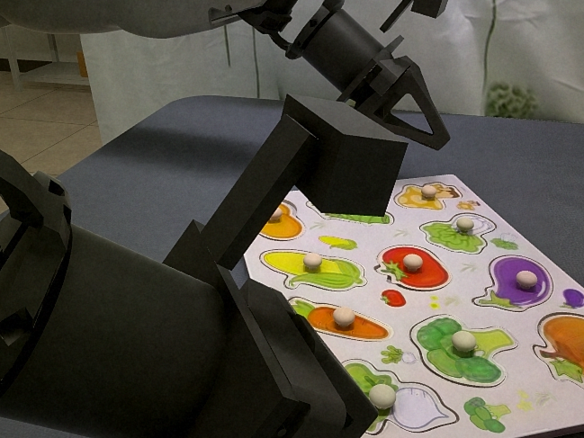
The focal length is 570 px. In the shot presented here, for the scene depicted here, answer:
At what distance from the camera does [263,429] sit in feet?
0.49

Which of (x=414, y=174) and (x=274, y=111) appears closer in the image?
(x=414, y=174)

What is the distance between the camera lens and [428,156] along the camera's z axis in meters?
0.63

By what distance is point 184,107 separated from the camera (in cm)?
79.6

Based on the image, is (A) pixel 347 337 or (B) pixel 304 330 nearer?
(B) pixel 304 330

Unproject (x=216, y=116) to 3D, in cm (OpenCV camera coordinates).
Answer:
(-10.2, -13.8, 75.9)

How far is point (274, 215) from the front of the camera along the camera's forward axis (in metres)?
0.48

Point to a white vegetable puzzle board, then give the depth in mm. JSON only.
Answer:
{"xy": [555, 409], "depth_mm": 302}

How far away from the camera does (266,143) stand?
18.0cm

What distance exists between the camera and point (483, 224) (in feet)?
1.57

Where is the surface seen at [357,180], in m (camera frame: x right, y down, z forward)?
(0.019, -0.011, 0.163)

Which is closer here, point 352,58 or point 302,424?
point 302,424

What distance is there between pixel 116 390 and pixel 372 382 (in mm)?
195

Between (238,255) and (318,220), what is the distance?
314mm

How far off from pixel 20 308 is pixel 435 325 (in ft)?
0.92

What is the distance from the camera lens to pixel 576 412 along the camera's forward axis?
11.81 inches

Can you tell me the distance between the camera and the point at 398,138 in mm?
167

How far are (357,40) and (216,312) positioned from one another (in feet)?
1.25
